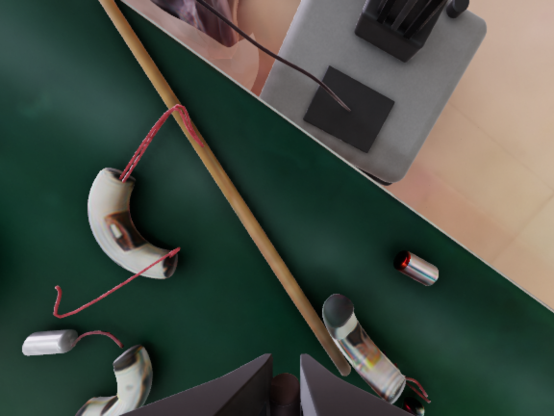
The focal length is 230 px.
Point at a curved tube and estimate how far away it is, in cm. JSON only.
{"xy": [350, 344], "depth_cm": 11.7}
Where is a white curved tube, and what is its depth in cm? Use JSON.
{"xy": [113, 240], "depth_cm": 10.6}
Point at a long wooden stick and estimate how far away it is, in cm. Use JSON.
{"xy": [267, 248], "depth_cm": 11.5}
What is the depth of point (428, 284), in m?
0.115
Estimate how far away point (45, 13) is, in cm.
10.3
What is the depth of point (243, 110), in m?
0.110
